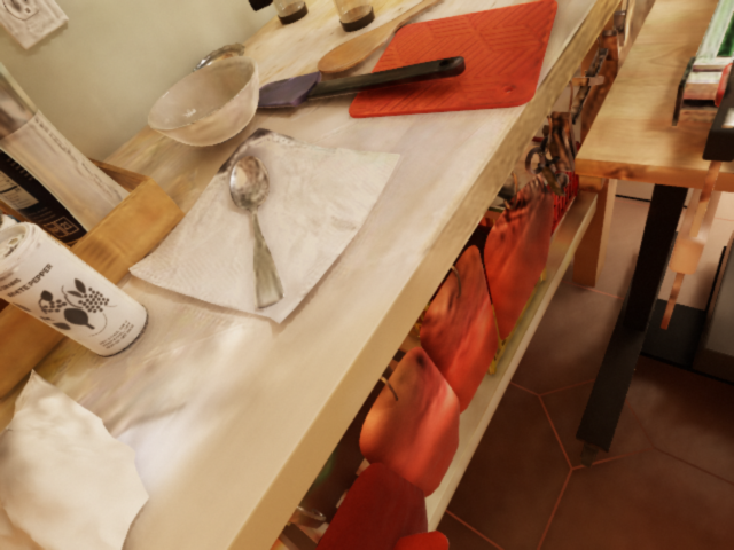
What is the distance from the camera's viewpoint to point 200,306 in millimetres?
355

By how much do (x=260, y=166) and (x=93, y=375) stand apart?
235mm

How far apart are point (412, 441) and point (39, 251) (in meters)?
0.375

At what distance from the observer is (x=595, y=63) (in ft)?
1.962

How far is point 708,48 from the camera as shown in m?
0.363

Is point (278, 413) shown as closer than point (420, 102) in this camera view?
Yes

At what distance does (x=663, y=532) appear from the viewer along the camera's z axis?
2.855 feet

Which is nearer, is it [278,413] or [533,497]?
[278,413]

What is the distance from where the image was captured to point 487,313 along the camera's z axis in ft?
1.855

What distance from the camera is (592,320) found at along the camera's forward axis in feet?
3.875

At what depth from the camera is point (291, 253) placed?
350 mm

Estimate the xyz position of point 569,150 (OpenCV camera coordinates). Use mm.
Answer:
(284, -175, 602)

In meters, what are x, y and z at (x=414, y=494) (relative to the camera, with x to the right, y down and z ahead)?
(0.054, 0.249, 0.486)

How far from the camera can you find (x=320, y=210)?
0.373 m

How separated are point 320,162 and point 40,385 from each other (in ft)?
0.930

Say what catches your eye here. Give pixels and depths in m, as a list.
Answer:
- white shaker [49,282]: 0.292 m
- red oven mitt [521,229]: 0.559 m
- black handled spatula [286,87]: 0.537 m
- white bowl [232,93]: 0.554 m
- white paper [304,234]: 0.360 m

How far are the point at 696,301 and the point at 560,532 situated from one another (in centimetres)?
68.6

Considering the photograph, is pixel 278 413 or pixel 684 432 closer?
pixel 278 413
